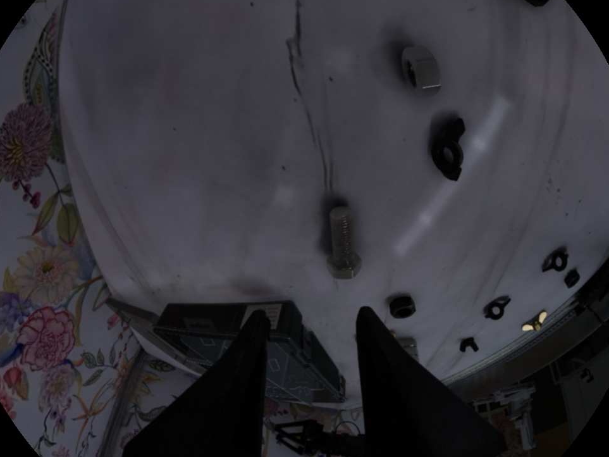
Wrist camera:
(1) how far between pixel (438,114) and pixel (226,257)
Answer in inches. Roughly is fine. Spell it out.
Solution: eight inches
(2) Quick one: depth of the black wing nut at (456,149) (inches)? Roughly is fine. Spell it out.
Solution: four inches
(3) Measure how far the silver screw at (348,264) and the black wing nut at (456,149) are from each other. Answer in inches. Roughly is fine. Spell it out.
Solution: four inches
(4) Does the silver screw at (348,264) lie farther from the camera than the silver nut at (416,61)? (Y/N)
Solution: Y
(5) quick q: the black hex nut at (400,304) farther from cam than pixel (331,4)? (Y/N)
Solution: Y
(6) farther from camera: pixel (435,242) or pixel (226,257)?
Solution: pixel (226,257)
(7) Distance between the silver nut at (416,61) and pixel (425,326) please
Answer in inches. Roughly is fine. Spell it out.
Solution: eleven inches
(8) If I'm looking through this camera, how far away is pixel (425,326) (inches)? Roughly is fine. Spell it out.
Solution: ten inches
